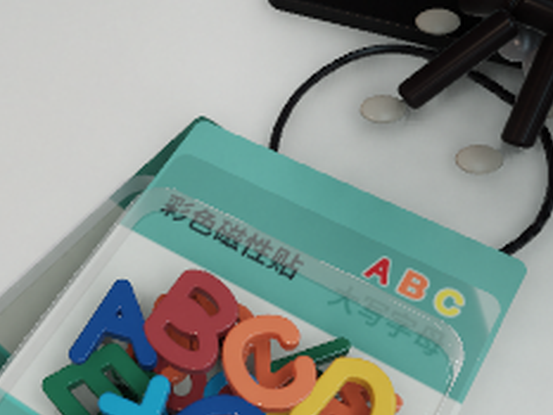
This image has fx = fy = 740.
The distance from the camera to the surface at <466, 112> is 14 inches.
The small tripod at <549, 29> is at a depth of 12 inches.
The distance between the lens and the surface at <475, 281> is 11 inches.
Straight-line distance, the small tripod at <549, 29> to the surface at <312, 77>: 4 inches.
